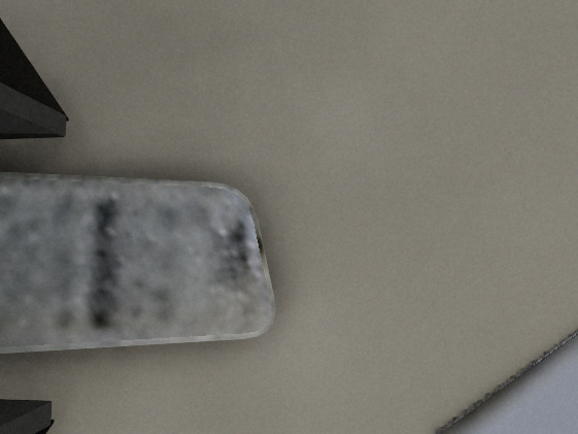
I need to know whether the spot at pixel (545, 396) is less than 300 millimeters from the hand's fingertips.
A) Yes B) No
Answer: A)
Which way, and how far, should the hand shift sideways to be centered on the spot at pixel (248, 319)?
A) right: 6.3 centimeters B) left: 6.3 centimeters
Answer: A)
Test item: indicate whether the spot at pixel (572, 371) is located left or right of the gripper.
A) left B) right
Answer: B)
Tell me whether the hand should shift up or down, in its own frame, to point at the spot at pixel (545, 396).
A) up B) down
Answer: B)
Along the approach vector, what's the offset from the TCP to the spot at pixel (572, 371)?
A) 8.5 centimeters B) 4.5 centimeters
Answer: A)
